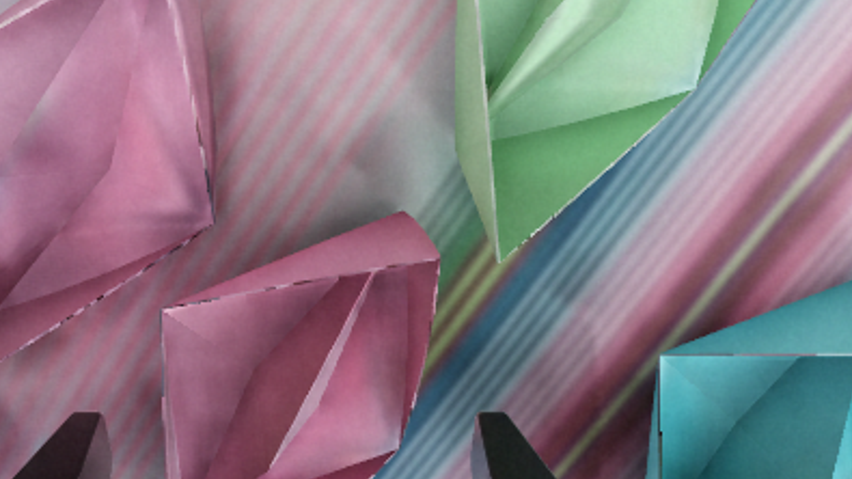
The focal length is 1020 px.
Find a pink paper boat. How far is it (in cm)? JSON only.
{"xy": [277, 406], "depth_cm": 14.8}
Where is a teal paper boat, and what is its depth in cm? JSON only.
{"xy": [736, 456], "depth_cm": 16.3}
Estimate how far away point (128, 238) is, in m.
0.150
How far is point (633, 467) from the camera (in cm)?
17.5
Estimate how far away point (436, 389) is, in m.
0.168
